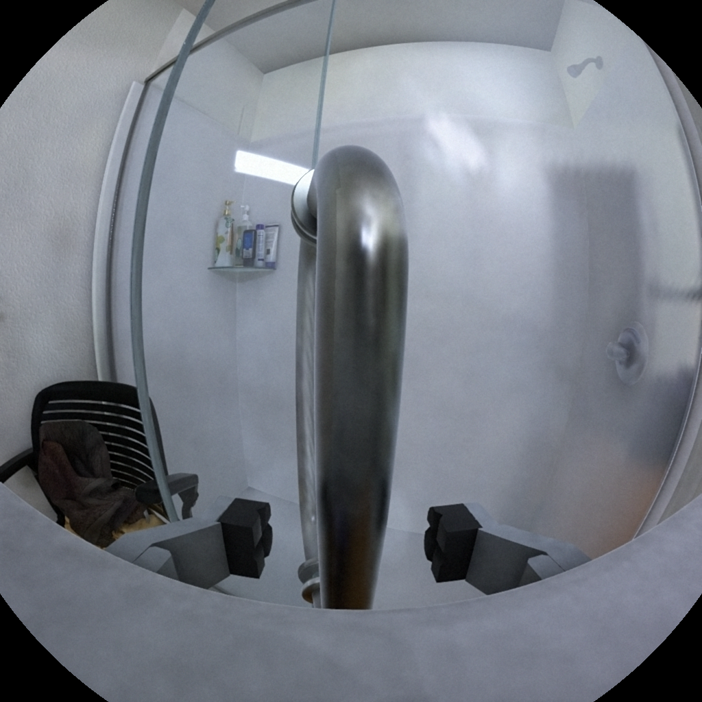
Q: is the point at 195,622 behind the point at 55,247 depth-wise
A: No.
Q: Q: distance between the black chair @ 120,389 and the point at 328,570 in centimetres?
A: About 74.8 centimetres.
Q: If I'm looking through this camera, how far away is the dark cloth @ 77,484 in centimetres?
A: About 41.6 centimetres.
Q: Between the point at 370,562 and the black chair @ 120,389, which is at greater depth?
A: The black chair @ 120,389.
Q: Work out how far the point at 89,190 is from the camera's viewpoint. I need it in centimetres.
A: About 54.7 centimetres.
Q: How much distance separates the camera from the point at 40,288 in centimetres?
A: About 47.1 centimetres.
Q: Out of the point at 328,570 and the point at 54,251, which one is the farther away?
A: The point at 54,251.
Q: What's the as-the-crow-flies distance from the point at 54,251 to the dark cloth @ 77,484 in centimetres?
A: About 63.1 centimetres.
